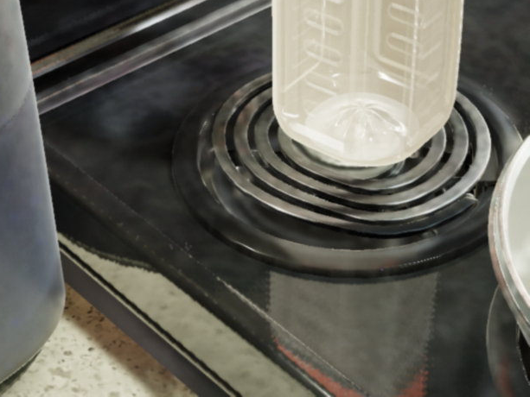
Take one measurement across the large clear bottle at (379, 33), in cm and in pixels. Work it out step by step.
Real span ≈ 9.6 cm
Edge pixels: (272, 33), (461, 33)
Span in pixels = 461 - 272 = 189 px
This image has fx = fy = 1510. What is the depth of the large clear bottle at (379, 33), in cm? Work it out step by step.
Distance from the camera = focal length * real span / span in pixels = 1510 * 9.6 / 189 = 76.7 cm
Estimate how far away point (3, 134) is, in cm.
66.9
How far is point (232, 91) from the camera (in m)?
0.855
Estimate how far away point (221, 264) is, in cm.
74.8
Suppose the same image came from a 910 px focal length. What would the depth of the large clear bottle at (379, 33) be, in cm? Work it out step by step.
Distance from the camera = focal length * real span / span in pixels = 910 * 9.6 / 189 = 46.2 cm
